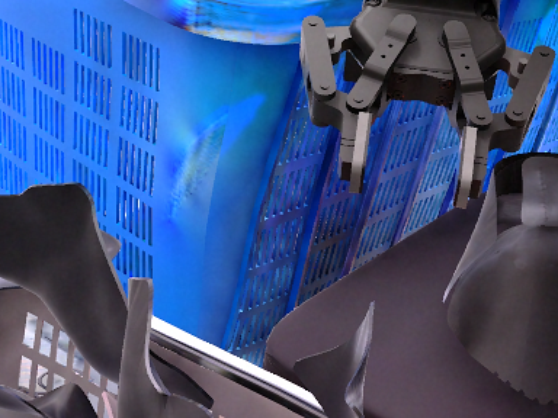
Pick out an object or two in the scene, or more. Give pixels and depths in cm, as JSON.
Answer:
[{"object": "dark grey curved sheet", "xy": [148, 395], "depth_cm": 56.6}]

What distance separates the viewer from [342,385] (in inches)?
26.36

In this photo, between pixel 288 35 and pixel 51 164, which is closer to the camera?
pixel 288 35

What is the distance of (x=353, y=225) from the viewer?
113.2 centimetres

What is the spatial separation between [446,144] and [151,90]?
30.5 cm

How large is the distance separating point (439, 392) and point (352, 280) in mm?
133

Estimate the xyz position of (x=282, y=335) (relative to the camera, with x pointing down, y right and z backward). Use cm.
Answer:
(8.0, 0.2, -84.9)

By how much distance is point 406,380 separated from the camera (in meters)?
0.82

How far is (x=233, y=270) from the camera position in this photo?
104.8 centimetres

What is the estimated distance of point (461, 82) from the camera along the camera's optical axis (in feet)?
2.24

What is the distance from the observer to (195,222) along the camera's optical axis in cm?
101.8

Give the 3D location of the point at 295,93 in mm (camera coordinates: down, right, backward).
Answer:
(-83, 12, -966)

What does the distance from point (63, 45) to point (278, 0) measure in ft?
0.74

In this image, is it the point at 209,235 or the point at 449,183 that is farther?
the point at 449,183

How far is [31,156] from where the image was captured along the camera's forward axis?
1133 mm

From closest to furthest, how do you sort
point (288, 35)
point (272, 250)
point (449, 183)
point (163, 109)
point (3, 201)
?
1. point (3, 201)
2. point (288, 35)
3. point (163, 109)
4. point (272, 250)
5. point (449, 183)

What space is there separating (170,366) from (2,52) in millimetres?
513

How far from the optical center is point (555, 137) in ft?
4.32
